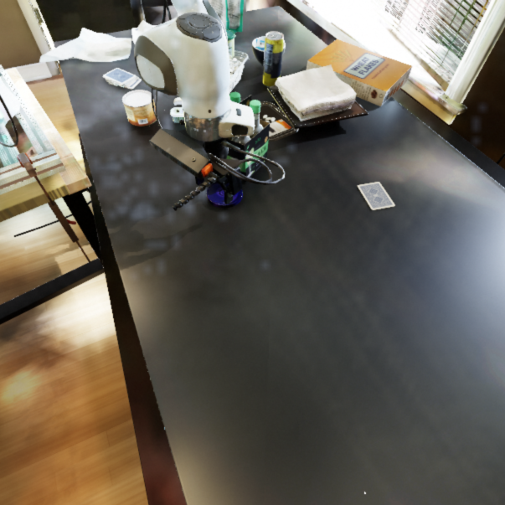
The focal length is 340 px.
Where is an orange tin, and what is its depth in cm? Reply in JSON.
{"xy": [136, 114], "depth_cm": 95.7}
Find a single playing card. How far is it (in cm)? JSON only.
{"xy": [372, 197], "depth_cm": 84.7}
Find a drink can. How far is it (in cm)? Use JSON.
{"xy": [270, 78], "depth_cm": 109.3}
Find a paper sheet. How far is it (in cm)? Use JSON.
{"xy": [90, 49], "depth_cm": 123.7}
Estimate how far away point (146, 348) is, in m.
0.621
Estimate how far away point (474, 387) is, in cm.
59.5
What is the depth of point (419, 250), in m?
0.760
